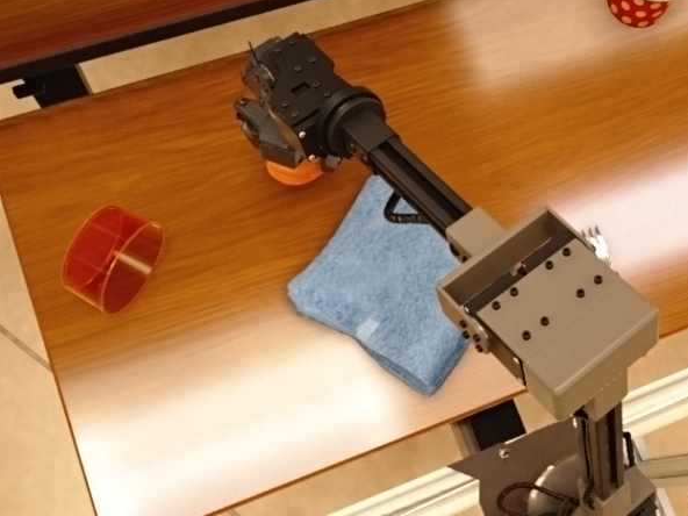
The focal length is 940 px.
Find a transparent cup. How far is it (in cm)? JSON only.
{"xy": [117, 245], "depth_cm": 72.9}
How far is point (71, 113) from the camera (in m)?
0.839
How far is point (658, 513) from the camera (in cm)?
141.8
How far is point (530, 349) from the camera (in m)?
0.462
